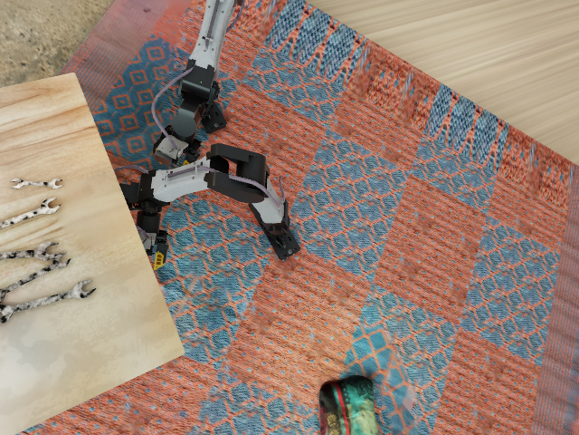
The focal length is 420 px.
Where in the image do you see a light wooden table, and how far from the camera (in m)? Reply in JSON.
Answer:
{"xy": [35, 387], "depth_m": 0.733}

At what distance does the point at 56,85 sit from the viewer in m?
0.89

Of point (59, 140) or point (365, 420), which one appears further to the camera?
point (365, 420)

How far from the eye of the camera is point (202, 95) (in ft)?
3.33

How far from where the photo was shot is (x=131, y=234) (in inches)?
33.29

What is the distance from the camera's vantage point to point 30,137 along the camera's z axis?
0.84 m

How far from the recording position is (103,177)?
86.1 centimetres

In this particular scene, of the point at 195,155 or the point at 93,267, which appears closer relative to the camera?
the point at 93,267

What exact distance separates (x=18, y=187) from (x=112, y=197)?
17.0 cm

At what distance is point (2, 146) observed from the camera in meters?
0.82

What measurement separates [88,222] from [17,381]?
0.30 metres

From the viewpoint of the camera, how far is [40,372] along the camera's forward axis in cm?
74.1

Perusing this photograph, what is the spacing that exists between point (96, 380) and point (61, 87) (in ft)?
1.97

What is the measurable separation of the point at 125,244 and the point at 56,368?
250 millimetres

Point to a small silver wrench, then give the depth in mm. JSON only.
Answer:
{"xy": [54, 180], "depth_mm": 830}

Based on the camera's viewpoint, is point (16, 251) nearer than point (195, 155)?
Yes

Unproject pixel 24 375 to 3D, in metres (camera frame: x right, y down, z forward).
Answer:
(-0.465, 0.277, 0.733)

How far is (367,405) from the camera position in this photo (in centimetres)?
113.8

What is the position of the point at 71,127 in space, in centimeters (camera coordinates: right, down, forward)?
(-45.4, -18.8, 87.1)
